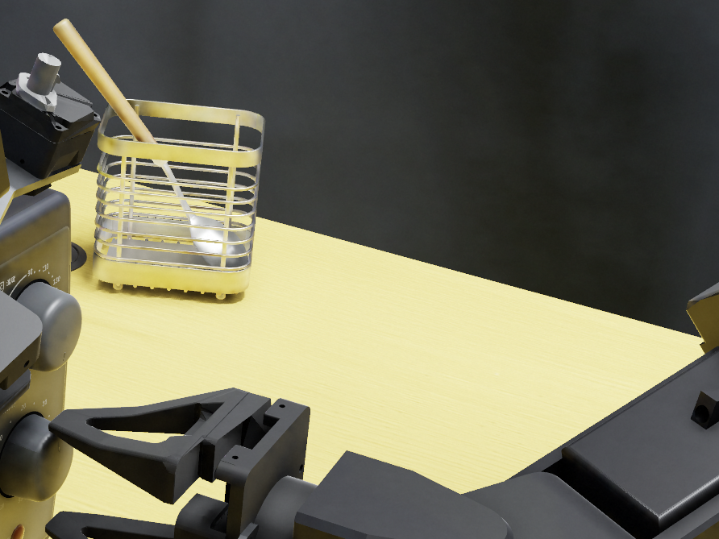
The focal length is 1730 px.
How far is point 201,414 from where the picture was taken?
2.357 ft

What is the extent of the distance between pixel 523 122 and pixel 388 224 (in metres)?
0.168

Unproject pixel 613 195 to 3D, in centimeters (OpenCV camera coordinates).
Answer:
(23.7, -6.9, 160.9)

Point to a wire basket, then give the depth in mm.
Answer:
(179, 258), 1120 mm

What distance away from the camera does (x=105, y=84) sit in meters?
1.081

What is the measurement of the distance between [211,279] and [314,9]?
0.564 m

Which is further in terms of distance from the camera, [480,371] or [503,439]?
[480,371]

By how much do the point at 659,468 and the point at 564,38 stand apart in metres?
0.894

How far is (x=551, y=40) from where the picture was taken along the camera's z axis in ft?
5.119

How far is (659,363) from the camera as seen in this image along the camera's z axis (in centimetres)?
107.5

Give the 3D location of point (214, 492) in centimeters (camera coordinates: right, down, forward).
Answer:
(-7.4, 11.5, 88.5)

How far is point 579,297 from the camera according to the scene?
165.7 centimetres

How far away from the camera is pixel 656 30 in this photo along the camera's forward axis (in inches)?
60.60

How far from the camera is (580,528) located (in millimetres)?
694

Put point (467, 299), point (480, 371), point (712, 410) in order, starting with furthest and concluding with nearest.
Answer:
point (467, 299)
point (480, 371)
point (712, 410)

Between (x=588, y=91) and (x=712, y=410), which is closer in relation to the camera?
(x=712, y=410)

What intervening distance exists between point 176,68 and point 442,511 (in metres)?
1.017

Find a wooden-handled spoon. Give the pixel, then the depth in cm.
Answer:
[66,38], 107.4 cm

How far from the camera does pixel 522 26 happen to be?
1559 mm
